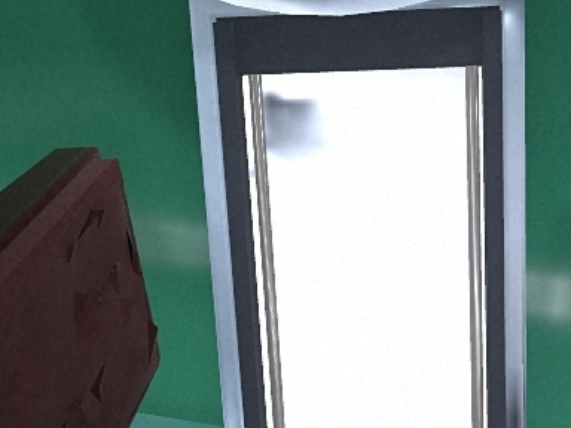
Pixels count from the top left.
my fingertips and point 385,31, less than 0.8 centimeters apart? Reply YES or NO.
NO
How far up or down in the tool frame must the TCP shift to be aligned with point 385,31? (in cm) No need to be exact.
2 centimeters up
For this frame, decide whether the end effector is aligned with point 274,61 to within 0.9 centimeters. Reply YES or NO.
NO
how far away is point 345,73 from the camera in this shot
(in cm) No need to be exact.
8 centimeters
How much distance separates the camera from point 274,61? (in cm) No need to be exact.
8 centimeters
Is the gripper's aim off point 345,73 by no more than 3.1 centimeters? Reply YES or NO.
YES
